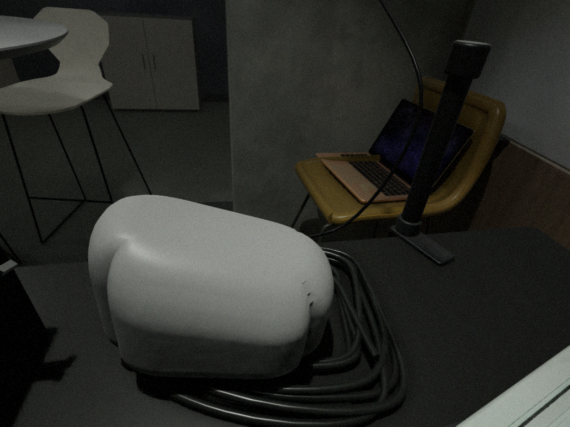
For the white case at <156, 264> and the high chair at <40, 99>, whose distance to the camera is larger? The high chair sits farther back.
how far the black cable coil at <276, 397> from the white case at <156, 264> I'd say 126 mm.
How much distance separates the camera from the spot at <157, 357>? Close to 192 mm.
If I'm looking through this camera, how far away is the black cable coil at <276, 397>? It's roughly 222 mm from the lens.
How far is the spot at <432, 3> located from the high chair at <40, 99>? I'd say 1504 mm.
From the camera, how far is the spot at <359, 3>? 969 mm, roughly.
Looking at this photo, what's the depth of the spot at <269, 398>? Estimated at 223 mm.
